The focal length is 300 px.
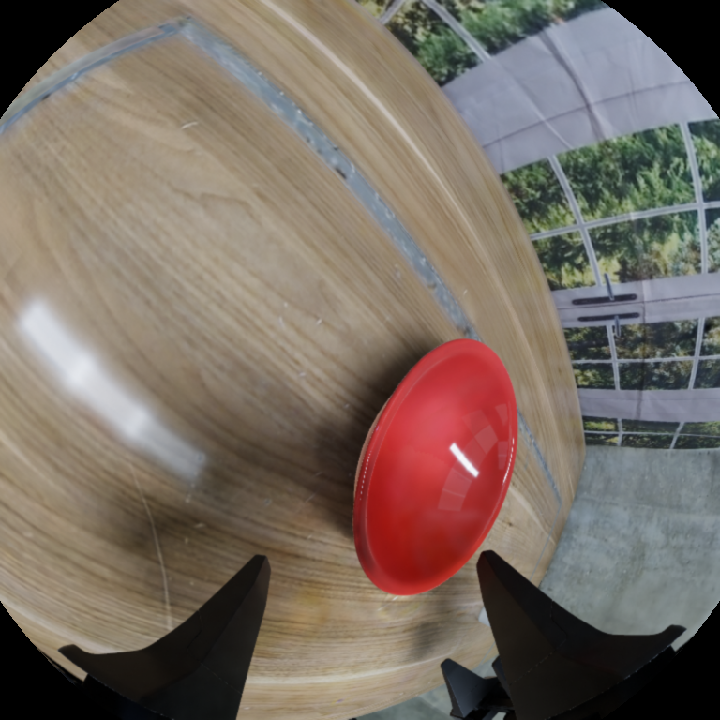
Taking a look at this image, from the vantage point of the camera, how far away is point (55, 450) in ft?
0.259

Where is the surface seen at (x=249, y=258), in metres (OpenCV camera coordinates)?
(-0.057, -0.052, 0.141)

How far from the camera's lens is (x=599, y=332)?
0.453 meters

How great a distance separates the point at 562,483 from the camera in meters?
0.566

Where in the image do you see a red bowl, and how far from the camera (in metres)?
(436, 509), 0.203 metres

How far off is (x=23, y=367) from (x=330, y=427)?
16.9 cm

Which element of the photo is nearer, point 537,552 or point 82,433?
point 82,433

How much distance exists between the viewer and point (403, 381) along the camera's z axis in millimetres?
130

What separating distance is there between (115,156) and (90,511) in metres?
0.174

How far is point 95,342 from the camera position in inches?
3.72

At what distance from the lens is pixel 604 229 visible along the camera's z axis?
0.303 meters

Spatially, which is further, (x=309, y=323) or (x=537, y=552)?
(x=537, y=552)

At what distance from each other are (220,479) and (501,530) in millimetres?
383

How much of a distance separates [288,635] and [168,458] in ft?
0.521

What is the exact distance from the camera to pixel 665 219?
22.0 cm

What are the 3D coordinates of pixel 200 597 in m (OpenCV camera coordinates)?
(-0.091, 0.135, 0.114)

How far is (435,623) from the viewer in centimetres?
25.8

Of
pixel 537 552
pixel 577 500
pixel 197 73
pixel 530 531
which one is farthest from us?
pixel 577 500
